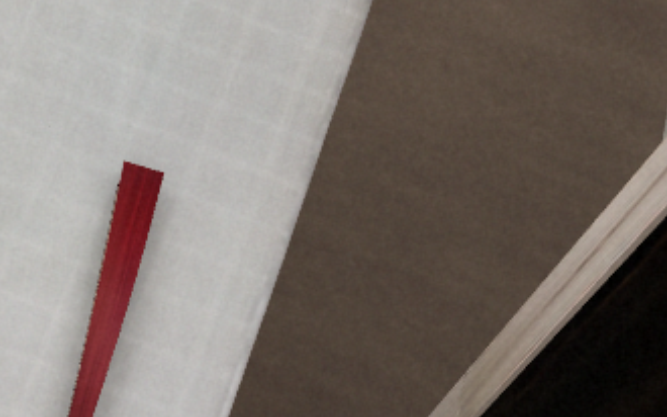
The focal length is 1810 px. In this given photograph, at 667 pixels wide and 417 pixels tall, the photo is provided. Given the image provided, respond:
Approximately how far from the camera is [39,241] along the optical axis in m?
1.242

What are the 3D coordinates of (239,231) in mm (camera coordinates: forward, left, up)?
(1281, 66, -16)

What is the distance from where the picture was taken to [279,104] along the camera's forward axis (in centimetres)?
133.4

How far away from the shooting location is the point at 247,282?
126.6cm

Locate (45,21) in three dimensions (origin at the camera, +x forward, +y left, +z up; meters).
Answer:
(1.318, 0.207, 0.134)

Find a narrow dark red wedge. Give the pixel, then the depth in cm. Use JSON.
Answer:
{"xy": [106, 320], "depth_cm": 118.9}

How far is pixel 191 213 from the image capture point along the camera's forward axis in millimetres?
1279

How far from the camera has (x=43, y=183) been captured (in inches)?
49.69

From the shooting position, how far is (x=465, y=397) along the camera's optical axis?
1538 millimetres

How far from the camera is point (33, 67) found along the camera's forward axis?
1.299 meters

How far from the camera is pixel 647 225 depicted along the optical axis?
3.812 ft

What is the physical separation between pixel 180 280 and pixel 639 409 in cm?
33.5
